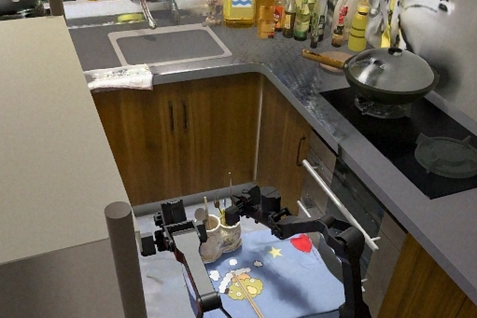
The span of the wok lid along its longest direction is 0.30 m.
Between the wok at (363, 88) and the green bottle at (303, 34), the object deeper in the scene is the green bottle.
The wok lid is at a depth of 1.82 m.
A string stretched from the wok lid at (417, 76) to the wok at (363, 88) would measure 0.20 m.
